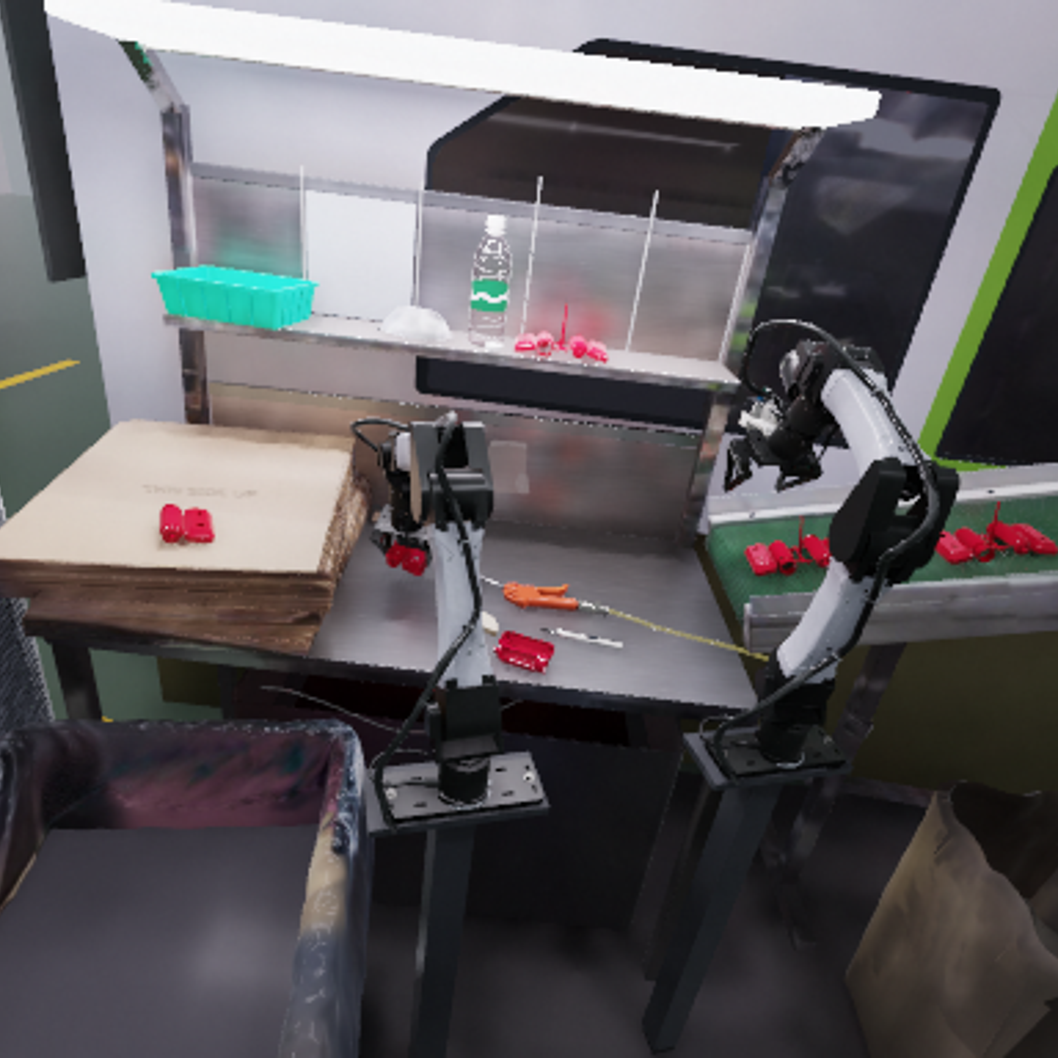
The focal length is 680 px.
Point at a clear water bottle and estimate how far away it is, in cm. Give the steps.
Pixel: (494, 271)
Opposite edges: (485, 344), (495, 229)
Size in pixels = sqrt((495 - 485)^2 + (344 - 229)^2) = 115 px
Actual size ≈ 20.0 cm
Distance from the camera = focal length * actual size / size in pixels = 680 * 20.0 / 115 = 118.3 cm
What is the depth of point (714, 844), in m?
1.08
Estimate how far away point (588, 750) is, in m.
1.28
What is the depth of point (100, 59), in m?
1.26
